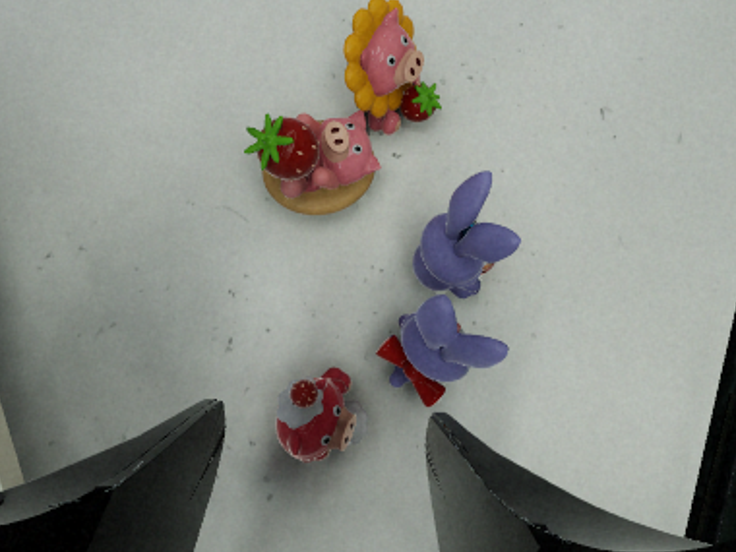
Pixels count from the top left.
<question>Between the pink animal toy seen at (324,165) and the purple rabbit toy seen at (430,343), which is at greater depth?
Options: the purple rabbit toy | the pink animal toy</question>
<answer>the pink animal toy</answer>
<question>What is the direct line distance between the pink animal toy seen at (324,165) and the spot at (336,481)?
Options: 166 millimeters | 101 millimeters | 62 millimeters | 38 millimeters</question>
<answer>166 millimeters</answer>
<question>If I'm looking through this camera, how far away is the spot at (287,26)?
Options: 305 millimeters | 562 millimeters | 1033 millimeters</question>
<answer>305 millimeters</answer>
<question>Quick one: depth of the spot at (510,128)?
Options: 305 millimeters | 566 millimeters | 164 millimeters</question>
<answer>305 millimeters</answer>
